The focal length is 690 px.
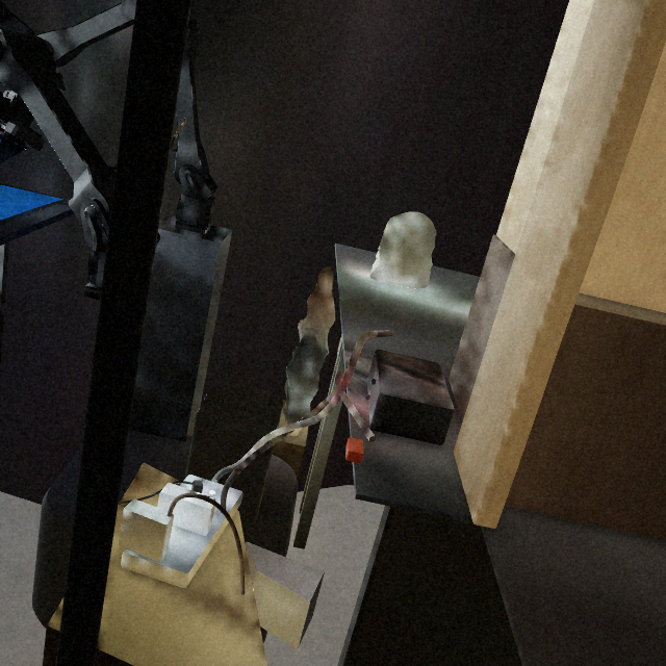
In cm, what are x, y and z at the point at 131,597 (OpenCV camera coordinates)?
(-23.8, 31.3, 81.3)

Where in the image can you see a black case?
(409, 406)

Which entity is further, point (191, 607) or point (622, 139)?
point (191, 607)

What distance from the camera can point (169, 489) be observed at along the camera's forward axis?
913 millimetres

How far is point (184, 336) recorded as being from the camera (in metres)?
1.422

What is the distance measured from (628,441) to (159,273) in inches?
38.90

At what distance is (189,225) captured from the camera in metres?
1.384

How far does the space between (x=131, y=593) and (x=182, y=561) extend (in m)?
0.069

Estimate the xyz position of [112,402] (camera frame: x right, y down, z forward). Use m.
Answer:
(-0.109, 0.034, 0.340)

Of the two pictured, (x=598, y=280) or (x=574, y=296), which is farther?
(x=598, y=280)

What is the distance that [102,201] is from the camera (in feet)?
2.879

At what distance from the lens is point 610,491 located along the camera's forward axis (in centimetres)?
66.4

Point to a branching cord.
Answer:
[337,380]

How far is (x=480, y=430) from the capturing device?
67.3 centimetres

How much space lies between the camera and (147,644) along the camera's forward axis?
755 mm

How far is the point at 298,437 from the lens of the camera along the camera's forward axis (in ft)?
5.250

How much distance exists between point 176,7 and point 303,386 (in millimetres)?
1328

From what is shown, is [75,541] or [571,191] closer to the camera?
[75,541]

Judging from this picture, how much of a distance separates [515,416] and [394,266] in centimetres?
81.4
